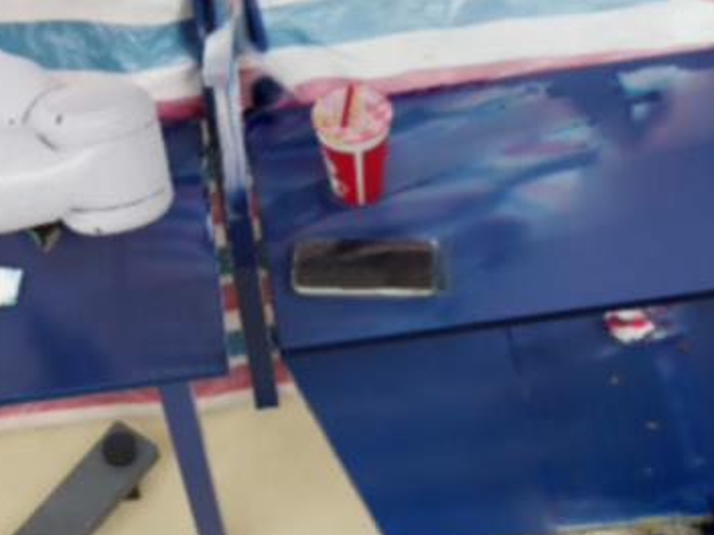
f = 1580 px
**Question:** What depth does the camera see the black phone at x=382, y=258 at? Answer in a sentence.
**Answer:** The depth is 1.90 metres.

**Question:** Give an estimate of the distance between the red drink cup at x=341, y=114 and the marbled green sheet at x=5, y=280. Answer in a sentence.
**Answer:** They're about 0.45 metres apart.

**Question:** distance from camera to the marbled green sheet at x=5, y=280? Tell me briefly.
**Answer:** Estimated at 1.90 metres.

